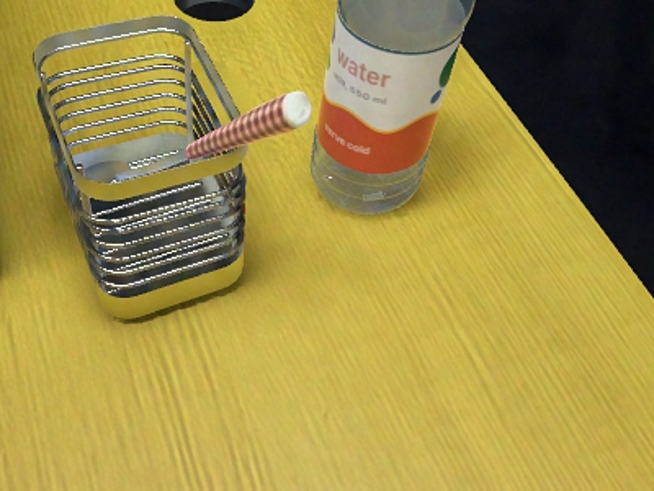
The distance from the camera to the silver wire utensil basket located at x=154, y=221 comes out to 375 mm.
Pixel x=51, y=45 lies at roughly 402 mm from the camera.
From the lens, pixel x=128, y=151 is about 476 mm away.
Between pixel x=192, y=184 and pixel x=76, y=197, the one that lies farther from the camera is pixel x=192, y=184.
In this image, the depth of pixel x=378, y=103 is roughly 409 mm.
